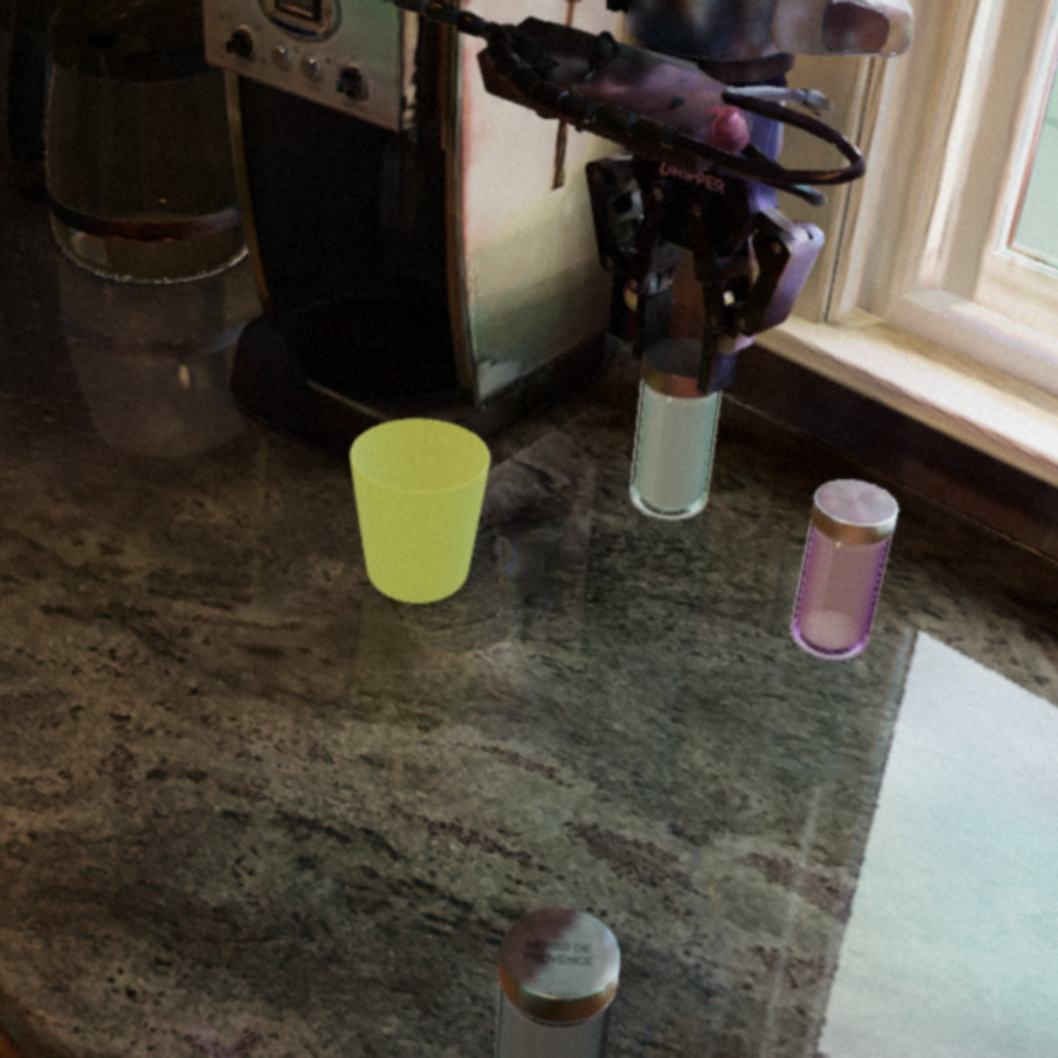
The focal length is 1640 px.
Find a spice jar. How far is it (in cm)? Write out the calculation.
Position in the image: (848, 574)
Endpoints: (798, 586), (875, 602)
Size in pixels = sqrt((875 - 798)**2 + (602 - 586)**2) = 79 px
True size ~ 4.2 cm
Distance = focal length * true size / size in pixels = 1640 * 4.2 / 79 = 87.2 cm
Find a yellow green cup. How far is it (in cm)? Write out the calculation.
Position in the image: (407, 552)
Endpoints: (394, 598), (426, 420)
Size in pixels = sqrt((426 - 394)**2 + (598 - 420)**2) = 181 px
True size ~ 10.2 cm
Distance = focal length * true size / size in pixels = 1640 * 10.2 / 181 = 92.4 cm
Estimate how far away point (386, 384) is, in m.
1.061
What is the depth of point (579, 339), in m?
1.114
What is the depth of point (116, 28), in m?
1.131
